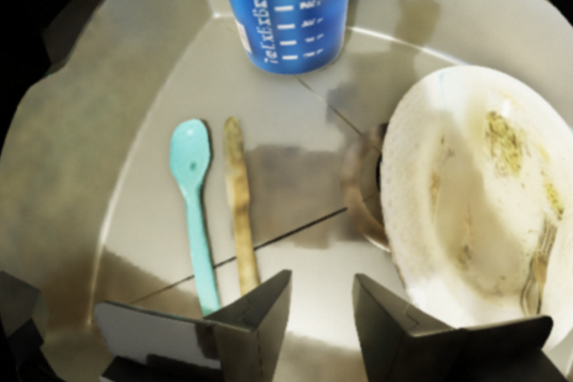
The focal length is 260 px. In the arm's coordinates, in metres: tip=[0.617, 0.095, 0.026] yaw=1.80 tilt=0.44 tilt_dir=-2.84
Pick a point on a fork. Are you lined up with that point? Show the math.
Fork: at (541, 265)
Going straight down, the gripper lands at: (320, 274)
Error right in the image ≈ 0.205 m
Error up in the image ≈ 0.008 m
Image right, in the arm's axes = (cos(yaw), sin(yaw)) = (cos(1.80), sin(1.80)) = (-0.227, 0.974)
Image up, in the arm's axes = (-sin(yaw), cos(yaw)) = (-0.974, -0.227)
Move = error right × image right + error up × image up = 0.205 × (-0.227, 0.974) + 0.008 × (-0.974, -0.227) = (-0.054, 0.198) m
Target = tip + move = (0.617, 0.095) + (-0.054, 0.198) = (0.563, 0.293) m
Length of the move = √((-0.054)² + 0.198²) = 0.205 m
Lined up (within 0.02 m)? 0.205 ≥ 0.02, so no
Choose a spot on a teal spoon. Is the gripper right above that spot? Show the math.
Teal spoon: at (193, 134)
Going straight down, the gripper lands at: (320, 274)
Error right in the image ≈ -0.115 m
Error up in the image ≈ 0.109 m
Image right, in the arm's axes = (cos(yaw), sin(yaw)) = (cos(1.80), sin(1.80)) = (-0.227, 0.974)
Image up, in the arm's axes = (-sin(yaw), cos(yaw)) = (-0.974, -0.227)
Move = error right × image right + error up × image up = -0.115 × (-0.227, 0.974) + 0.109 × (-0.974, -0.227) = (-0.080, -0.137) m
Target = tip + move = (0.617, 0.095) + (-0.080, -0.137) = (0.537, -0.042) m
Length of the move = √((-0.080)² + (-0.137)²) = 0.159 m
Lined up (within 0.02 m)? 0.159 ≥ 0.02, so no
